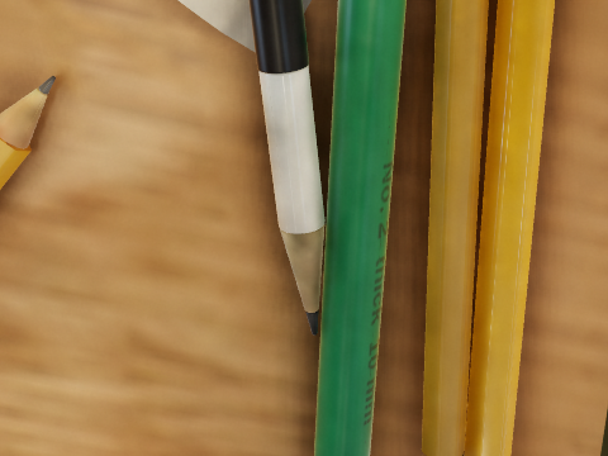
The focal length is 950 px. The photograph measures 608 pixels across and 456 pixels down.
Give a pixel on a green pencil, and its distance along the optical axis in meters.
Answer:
[357, 251], 0.145 meters

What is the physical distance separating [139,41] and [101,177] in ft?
0.076

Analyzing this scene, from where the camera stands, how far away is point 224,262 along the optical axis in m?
0.158

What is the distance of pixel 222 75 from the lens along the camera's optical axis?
14.6 cm

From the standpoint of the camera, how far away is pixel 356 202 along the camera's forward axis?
14.2 centimetres

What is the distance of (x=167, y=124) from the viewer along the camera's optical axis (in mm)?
149

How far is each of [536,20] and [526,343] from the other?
58 mm

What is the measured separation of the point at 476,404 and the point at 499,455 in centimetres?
1.0

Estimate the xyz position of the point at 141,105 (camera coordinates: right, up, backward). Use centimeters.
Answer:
(-2.5, 1.9, -14.8)

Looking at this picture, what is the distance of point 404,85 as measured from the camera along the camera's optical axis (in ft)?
0.485

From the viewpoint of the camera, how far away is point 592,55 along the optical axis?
147mm

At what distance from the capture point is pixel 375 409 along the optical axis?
169 millimetres

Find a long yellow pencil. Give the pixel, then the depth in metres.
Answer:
(513, 42), 0.136 metres

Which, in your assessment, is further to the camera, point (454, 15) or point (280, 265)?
point (280, 265)

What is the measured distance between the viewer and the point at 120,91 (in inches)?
5.79

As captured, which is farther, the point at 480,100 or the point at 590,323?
the point at 590,323

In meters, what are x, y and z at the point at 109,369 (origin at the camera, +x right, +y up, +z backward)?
(-0.034, -0.025, -0.165)
